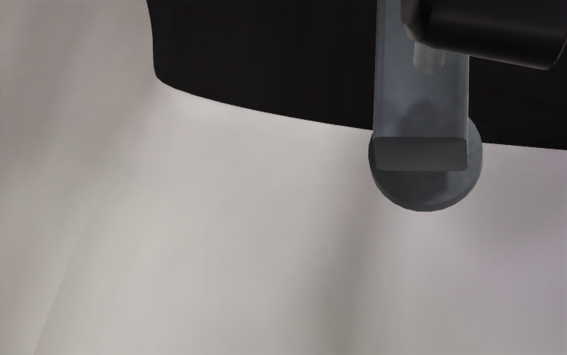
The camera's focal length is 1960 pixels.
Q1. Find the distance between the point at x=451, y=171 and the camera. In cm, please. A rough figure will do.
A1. The camera is 62 cm from the point at x=451, y=171.

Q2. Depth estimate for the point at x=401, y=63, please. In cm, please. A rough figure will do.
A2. Roughly 60 cm from the viewpoint.

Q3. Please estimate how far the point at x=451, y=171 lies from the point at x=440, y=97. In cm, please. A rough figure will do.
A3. approx 3 cm

